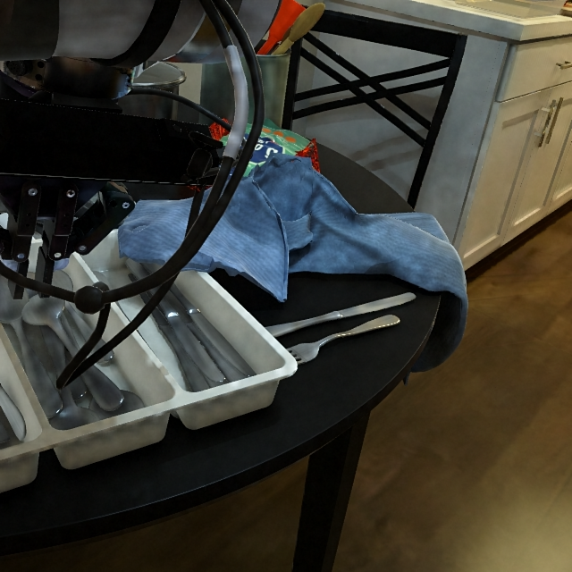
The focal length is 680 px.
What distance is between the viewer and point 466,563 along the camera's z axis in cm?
134.3

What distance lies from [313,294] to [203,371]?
195mm

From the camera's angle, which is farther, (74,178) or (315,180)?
(315,180)

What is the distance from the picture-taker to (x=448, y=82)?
1.70m

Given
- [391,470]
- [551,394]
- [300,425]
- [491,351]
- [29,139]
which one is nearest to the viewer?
[29,139]

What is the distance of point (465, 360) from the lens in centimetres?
196.7

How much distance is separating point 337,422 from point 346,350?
0.10 metres

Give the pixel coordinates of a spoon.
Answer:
[45, 316]

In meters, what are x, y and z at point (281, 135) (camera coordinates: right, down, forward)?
(-0.007, -0.219, 0.989)

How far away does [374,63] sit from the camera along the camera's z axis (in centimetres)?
205.6

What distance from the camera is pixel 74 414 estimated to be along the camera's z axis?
19.93 inches

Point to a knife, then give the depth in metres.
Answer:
[285, 328], 0.644 metres

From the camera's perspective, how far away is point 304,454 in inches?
20.83

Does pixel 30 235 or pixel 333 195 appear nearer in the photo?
pixel 30 235

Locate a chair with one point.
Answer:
(386,36)

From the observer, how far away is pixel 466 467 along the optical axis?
157.9 cm

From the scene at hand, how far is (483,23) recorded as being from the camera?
1.80 m

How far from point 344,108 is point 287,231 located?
4.990 ft

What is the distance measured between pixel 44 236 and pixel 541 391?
5.447 feet

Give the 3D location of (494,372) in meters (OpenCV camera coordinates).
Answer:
(0.595, 0.246, 1.935)
